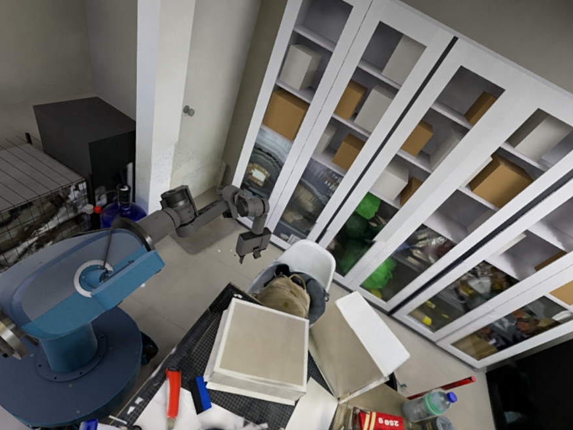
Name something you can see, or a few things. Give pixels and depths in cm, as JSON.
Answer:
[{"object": "red packet", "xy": [379, 421], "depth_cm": 90.7}, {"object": "large white cardboard box", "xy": [360, 349], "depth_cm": 83.5}, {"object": "red utility cutter", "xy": [175, 375], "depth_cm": 82.0}]

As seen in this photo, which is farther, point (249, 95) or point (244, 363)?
point (249, 95)

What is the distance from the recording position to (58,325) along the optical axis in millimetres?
598

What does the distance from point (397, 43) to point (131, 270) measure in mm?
1955

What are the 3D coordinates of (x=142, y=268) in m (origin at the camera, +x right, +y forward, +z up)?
(-0.317, 0.591, -0.118)

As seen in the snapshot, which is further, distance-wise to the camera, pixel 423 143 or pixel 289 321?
pixel 423 143

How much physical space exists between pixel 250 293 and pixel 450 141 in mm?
1544

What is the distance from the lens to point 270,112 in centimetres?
197.2

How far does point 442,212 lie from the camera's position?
7.004 ft

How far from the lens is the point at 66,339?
0.980 m

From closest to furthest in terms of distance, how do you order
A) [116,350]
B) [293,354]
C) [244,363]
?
[244,363]
[293,354]
[116,350]

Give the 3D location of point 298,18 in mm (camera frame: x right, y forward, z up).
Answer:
(77, 1743, 1219)

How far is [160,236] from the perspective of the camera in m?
0.907

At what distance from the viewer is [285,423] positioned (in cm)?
85.0

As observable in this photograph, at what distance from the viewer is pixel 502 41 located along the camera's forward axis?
1.621 m

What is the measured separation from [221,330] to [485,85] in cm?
200.8

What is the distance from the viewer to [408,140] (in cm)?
176.3

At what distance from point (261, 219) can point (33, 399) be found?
3.825ft
